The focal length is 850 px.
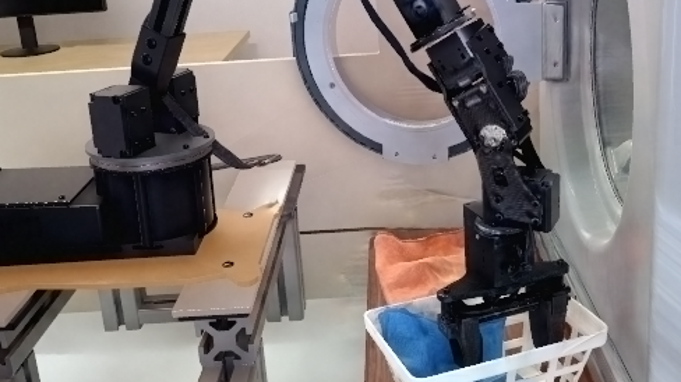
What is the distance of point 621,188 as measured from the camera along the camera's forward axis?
700 millimetres

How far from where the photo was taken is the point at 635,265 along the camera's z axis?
1.737ft

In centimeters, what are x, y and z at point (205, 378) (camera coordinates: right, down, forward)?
(-9.5, 13.2, 61.3)

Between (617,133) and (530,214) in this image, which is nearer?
(530,214)

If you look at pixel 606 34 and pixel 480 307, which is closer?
pixel 480 307

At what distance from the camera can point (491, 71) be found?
0.535 metres

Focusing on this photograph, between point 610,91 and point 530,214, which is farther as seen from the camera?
point 610,91

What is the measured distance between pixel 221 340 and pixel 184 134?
17.1cm

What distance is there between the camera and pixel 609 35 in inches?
29.00

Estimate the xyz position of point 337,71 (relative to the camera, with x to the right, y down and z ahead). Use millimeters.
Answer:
(-3, -120, 854)

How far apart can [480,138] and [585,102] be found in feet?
0.852

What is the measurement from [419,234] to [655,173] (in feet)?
1.472

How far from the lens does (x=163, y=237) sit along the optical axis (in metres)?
0.663

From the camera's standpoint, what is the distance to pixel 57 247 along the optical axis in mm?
668

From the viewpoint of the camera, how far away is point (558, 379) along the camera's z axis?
0.635 metres

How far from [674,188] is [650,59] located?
0.075 m

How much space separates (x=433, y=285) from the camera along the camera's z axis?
2.515 ft
